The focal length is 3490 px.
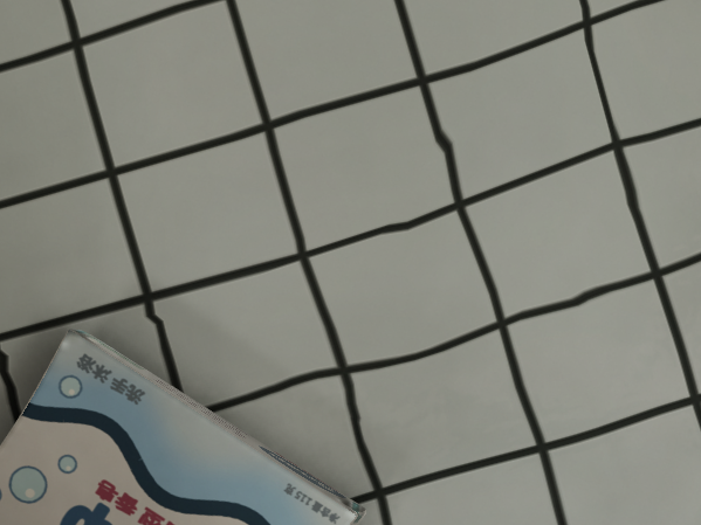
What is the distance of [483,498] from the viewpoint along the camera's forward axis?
1008 mm

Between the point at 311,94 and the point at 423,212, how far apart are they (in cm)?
4.8

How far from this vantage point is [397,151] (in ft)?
3.337

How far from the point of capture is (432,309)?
1014 millimetres

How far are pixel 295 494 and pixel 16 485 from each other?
7.9cm

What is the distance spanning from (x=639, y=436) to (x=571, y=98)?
10.0 cm

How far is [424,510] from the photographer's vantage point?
3.311 ft

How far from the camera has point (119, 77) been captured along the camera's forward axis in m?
1.024

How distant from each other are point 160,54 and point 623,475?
182 mm

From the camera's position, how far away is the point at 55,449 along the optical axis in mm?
986

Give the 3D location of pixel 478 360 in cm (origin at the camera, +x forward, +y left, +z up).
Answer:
(101.3, -3.7, -2.9)

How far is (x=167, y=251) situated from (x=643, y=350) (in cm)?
14.1

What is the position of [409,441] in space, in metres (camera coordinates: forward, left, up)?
(1.012, -0.017, -0.052)

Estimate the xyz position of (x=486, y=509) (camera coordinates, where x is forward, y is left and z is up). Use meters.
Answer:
(1.008, -0.039, -0.071)

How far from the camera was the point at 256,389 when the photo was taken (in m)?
1.017

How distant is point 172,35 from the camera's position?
1.024 meters

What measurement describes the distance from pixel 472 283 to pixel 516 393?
3.4 centimetres

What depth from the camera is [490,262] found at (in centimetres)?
101.4
